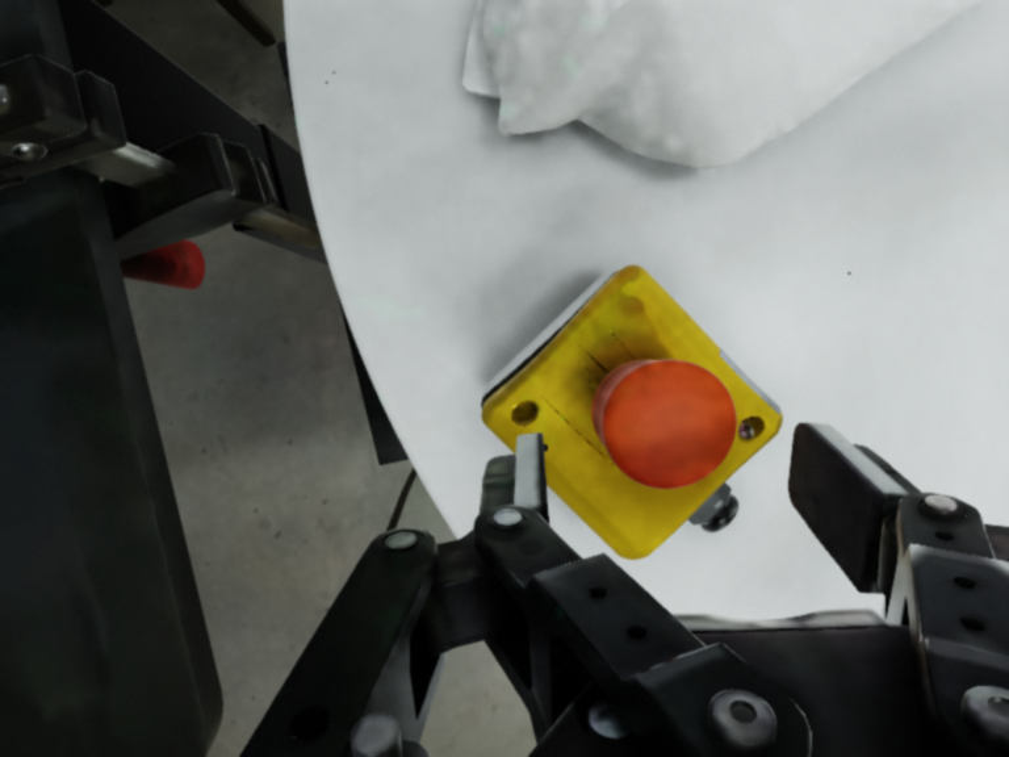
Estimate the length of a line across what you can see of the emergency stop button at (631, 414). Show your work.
True size ≈ 10.4 cm
Edge pixels: (546, 328), (734, 519)
Size in the image = √((734 − 546)² + (519 − 328)²) = 268 px
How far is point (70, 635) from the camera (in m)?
0.22
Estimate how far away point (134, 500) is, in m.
0.22
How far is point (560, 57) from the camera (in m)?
0.23
